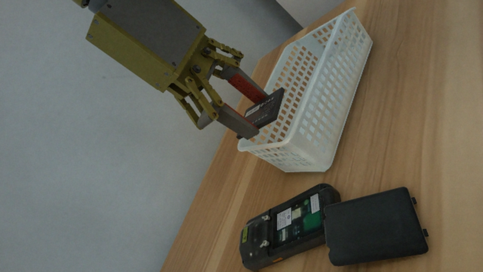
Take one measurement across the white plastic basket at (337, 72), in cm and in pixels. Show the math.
Actual size ≈ 26.3 cm
Edges: (278, 167), (351, 8)
Size in the image = √((351 − 278)² + (167 − 8)²) = 175 px
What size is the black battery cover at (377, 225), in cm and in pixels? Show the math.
Actual size ≈ 8.5 cm
Edges: (325, 233), (418, 219)
Size in the image = √((418 − 325)² + (233 − 219)²) = 94 px
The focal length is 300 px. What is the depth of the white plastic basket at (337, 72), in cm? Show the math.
Distance = focal length × actual size ÷ size in the image = 300 × 26.3 ÷ 175 = 45.1 cm
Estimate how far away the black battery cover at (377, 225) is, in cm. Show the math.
Distance = focal length × actual size ÷ size in the image = 300 × 8.5 ÷ 94 = 27.1 cm
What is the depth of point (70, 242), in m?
0.541
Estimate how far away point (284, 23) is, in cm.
101.9
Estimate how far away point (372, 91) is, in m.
0.414
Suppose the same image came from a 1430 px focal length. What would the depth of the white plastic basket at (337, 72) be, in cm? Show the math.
Distance = focal length × actual size ÷ size in the image = 1430 × 26.3 ÷ 175 = 214.9 cm
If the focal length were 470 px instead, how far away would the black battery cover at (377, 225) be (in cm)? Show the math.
Distance = focal length × actual size ÷ size in the image = 470 × 8.5 ÷ 94 = 42.5 cm
